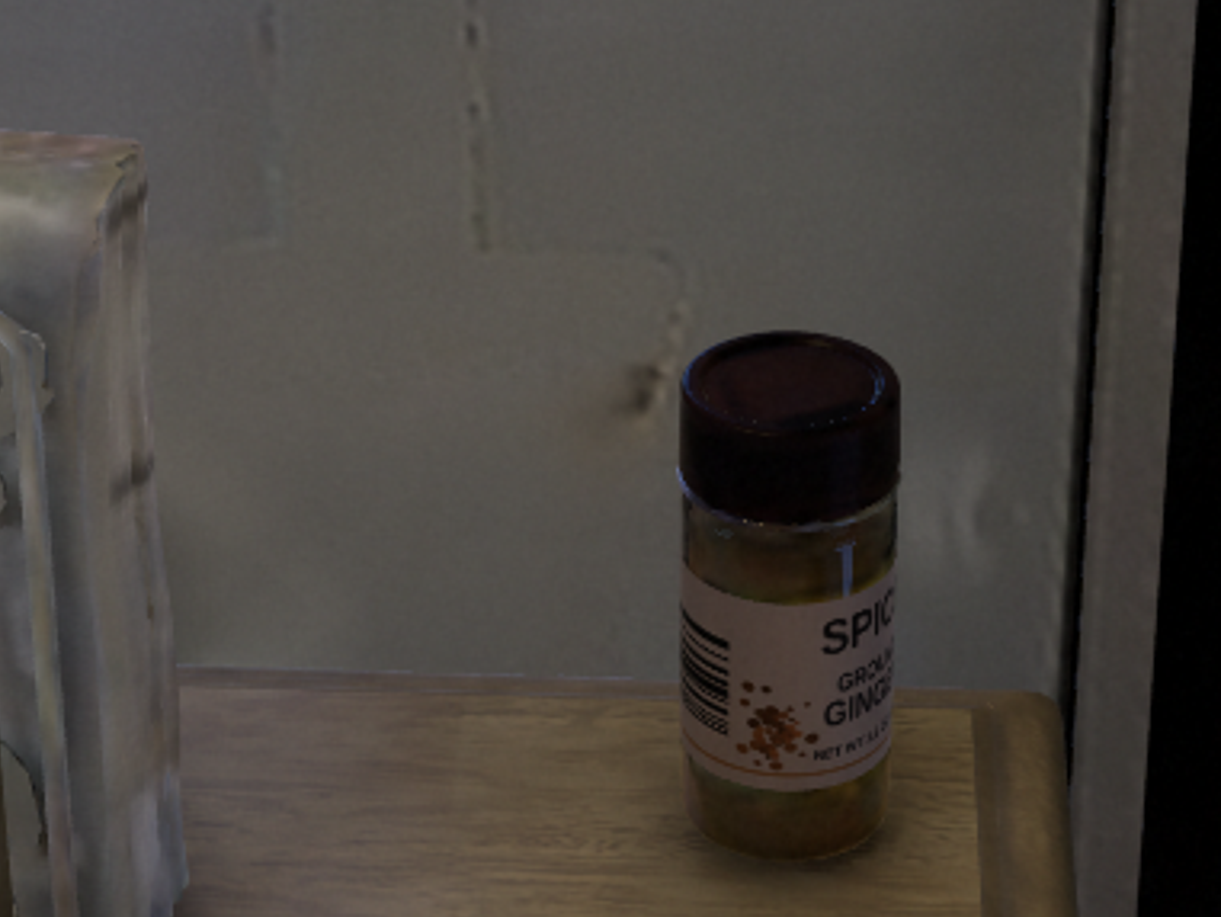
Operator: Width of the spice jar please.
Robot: 4.3 centimetres
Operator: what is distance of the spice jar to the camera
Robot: 89.3 centimetres
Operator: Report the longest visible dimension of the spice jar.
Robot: 11.0 centimetres
